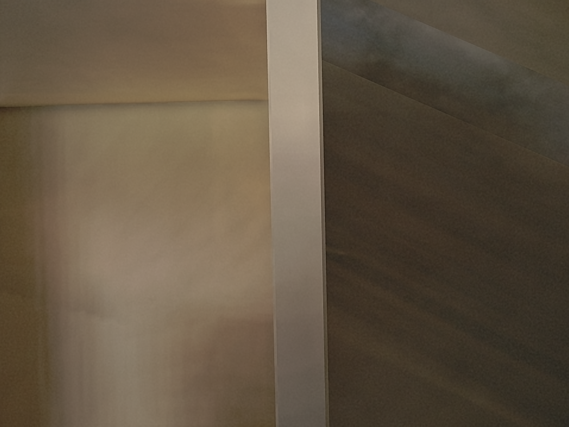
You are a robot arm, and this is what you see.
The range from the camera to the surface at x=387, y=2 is 0.159 m.
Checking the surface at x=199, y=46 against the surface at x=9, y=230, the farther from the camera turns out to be the surface at x=9, y=230.
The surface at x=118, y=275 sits 0.140 m from the camera.
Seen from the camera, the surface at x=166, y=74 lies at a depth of 0.109 m.
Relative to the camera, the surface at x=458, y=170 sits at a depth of 0.159 m.
